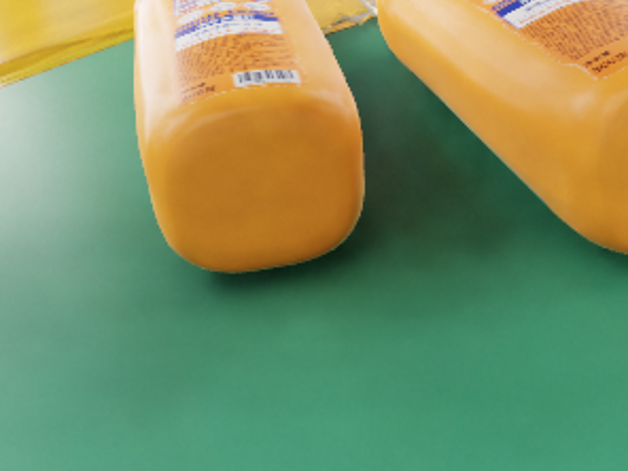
**Question:** Is it the spot at pixel (x=412, y=102) or the spot at pixel (x=559, y=79) that's closer to the camera?
**Answer:** The spot at pixel (x=559, y=79)

**Question:** What is the depth value of the orange bottle @ (x=245, y=185)? I need it in centimetres.
**Answer:** 54.4 cm

**Question:** Compute the depth of the spot at pixel (x=96, y=181) in camera coordinates. I need it in centimetres.
**Answer:** 67.3 cm

